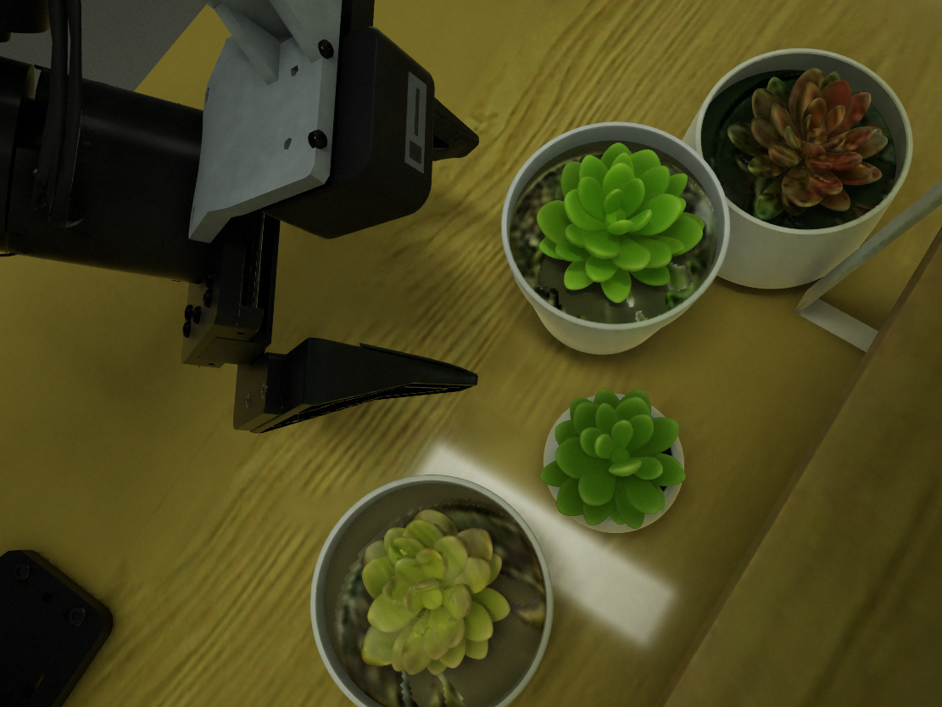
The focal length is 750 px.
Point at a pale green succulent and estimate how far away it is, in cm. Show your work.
Pixel: (443, 609)
Edges: (310, 603), (553, 603)
Apparent span = 553 - 310 = 243 px
True span ≈ 9.2 cm
Distance from the camera = focal length × true span / apparent span = 750 × 9.2 / 243 = 28.4 cm
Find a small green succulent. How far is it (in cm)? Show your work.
Pixel: (585, 468)
Edges: (583, 524), (647, 395)
Apparent span = √((647 - 583)² + (524 - 395)²) = 144 px
True span ≈ 6.4 cm
Distance from the camera = focal length × true span / apparent span = 750 × 6.4 / 144 = 33.3 cm
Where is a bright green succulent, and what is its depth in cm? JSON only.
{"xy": [630, 268], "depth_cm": 28.2}
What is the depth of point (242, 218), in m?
0.223
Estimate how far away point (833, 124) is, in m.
0.315
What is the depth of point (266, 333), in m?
0.237
